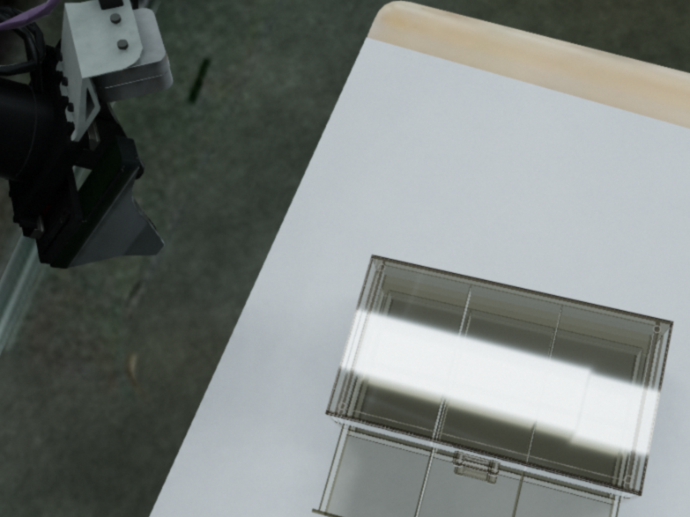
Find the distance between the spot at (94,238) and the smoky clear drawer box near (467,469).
It's about 34.1 centimeters.
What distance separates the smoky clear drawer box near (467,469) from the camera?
That's 67.4 centimeters.
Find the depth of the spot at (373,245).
Close to 79.8 centimeters.
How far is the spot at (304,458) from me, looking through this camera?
Looks like 73.8 centimeters.
